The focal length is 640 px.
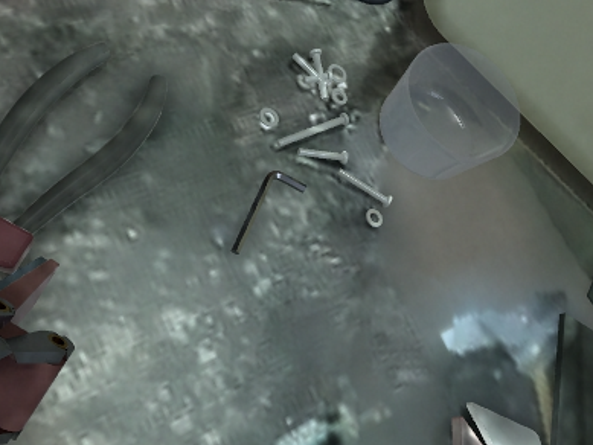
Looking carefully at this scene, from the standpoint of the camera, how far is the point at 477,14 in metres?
0.35

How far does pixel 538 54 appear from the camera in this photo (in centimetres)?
34.4

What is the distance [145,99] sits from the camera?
0.30 m

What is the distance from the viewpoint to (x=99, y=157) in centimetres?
28.2

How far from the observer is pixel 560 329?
0.36 metres

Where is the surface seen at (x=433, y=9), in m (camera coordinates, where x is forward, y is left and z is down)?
(0.370, -0.079, -0.123)

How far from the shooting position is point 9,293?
192 mm

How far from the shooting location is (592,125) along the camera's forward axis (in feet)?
1.16

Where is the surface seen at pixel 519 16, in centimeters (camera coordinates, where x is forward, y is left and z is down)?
(33.7, -11.7, -10.9)

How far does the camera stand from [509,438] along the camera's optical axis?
1.021ft
